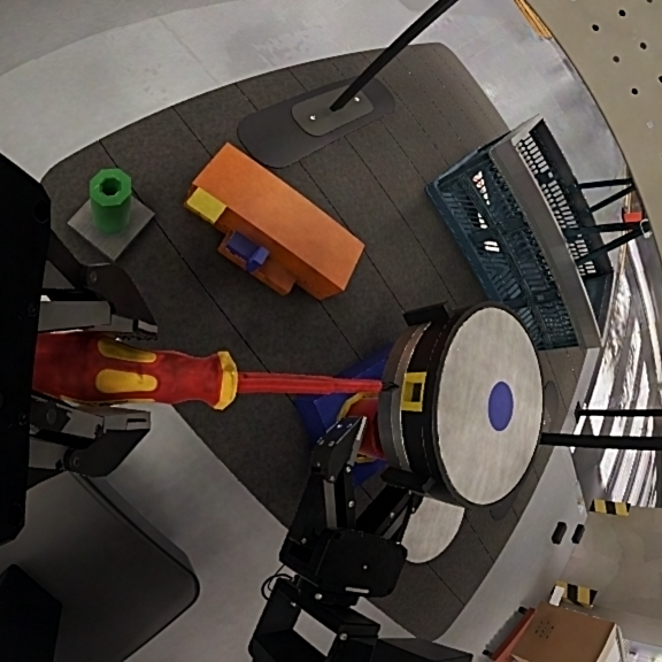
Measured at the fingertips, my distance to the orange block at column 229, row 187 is 186 millimeters.
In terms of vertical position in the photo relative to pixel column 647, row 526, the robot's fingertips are further up.
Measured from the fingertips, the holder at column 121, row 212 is 142 millimeters away.
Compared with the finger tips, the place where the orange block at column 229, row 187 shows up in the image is higher.
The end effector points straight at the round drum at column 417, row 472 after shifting 147 millimeters to the right and 63 millimeters down.
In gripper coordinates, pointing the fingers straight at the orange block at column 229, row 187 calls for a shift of 12 millimeters to the right and 153 millimeters up.
